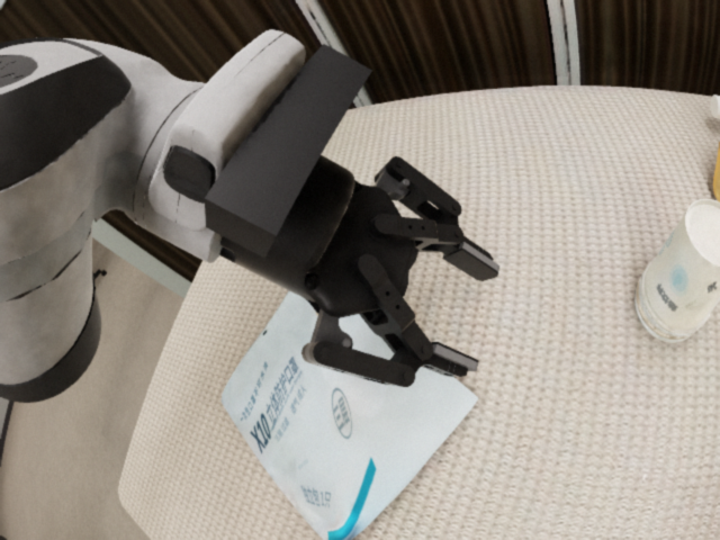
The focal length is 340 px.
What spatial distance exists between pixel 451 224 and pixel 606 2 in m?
0.480

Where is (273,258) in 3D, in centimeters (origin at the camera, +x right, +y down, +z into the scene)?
(-4.1, -0.6, 15.8)

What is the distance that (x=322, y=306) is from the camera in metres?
0.174

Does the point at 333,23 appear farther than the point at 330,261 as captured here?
Yes

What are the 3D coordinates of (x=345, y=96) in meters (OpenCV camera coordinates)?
(-0.006, -0.069, 0.124)

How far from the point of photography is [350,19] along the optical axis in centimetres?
54.3

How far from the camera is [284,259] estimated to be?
158 mm

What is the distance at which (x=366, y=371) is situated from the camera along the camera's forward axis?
0.557 feet

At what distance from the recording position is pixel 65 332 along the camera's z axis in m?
0.119

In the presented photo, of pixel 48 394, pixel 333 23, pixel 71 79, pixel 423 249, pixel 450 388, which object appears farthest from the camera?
pixel 333 23

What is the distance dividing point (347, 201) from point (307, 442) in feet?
0.745

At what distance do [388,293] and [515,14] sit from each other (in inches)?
20.10

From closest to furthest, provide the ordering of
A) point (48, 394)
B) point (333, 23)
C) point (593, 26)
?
point (48, 394) < point (593, 26) < point (333, 23)

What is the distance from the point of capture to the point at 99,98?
9.2cm

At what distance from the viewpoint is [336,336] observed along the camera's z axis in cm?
17.6

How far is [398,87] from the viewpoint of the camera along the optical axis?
0.657m

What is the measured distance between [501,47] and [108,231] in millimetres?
1097

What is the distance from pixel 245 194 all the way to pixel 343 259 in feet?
0.287

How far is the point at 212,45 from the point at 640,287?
791 mm

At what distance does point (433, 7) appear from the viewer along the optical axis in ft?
1.469

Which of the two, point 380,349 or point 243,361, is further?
point 243,361

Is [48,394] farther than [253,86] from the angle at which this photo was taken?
Yes

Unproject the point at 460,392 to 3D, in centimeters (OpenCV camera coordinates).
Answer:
(8.2, 9.9, 25.8)
